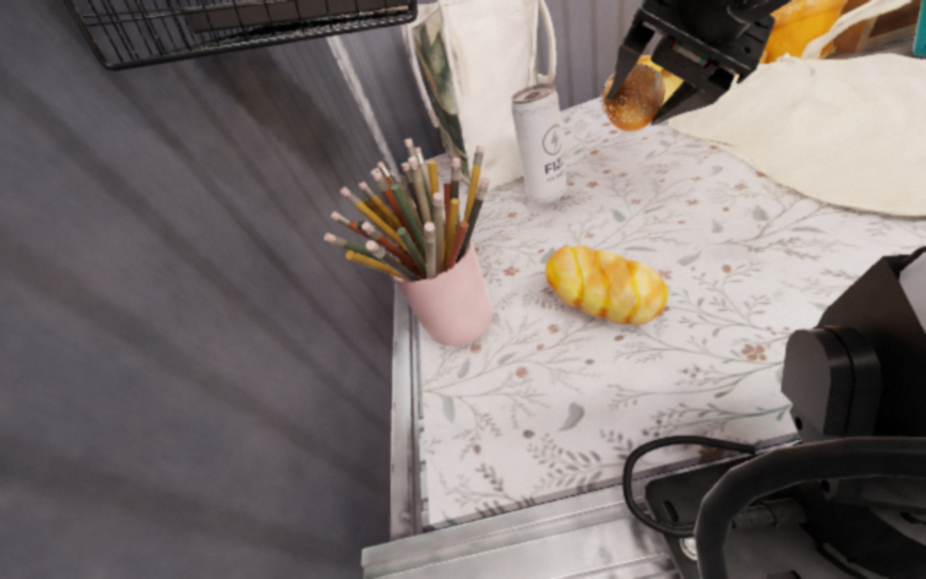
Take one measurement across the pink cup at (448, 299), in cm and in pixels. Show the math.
Real size ≈ 7.7 cm
Edge pixels: (415, 315), (485, 283)
Size in the image = sqrt((485 - 415)^2 + (315 - 283)^2) = 77 px
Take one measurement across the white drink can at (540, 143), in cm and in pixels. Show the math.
Real size ≈ 5.7 cm
Edge pixels: (518, 146), (562, 141)
Size in the image = sqrt((562 - 518)^2 + (146 - 141)^2) = 44 px
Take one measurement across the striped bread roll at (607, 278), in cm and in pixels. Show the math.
Real size ≈ 6.1 cm
Edge pixels: (595, 316), (616, 253)
Size in the image = sqrt((616 - 595)^2 + (316 - 253)^2) = 66 px
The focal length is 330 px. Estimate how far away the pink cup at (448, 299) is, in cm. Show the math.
Depth = focal length * real size / size in the image = 330 * 7.7 / 77 = 33.0 cm
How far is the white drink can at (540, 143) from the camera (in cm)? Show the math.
Depth = focal length * real size / size in the image = 330 * 5.7 / 44 = 42.8 cm
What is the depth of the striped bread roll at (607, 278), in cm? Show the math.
Depth = focal length * real size / size in the image = 330 * 6.1 / 66 = 30.5 cm
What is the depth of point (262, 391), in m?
0.21
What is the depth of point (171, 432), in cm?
14.9
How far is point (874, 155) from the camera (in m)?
0.34
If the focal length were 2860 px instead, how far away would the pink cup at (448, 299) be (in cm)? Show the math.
Depth = focal length * real size / size in the image = 2860 * 7.7 / 77 = 286.0 cm
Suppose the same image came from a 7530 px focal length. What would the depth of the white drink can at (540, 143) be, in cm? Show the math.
Depth = focal length * real size / size in the image = 7530 * 5.7 / 44 = 975.5 cm
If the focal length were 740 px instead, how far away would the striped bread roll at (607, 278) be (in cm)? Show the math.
Depth = focal length * real size / size in the image = 740 * 6.1 / 66 = 68.4 cm
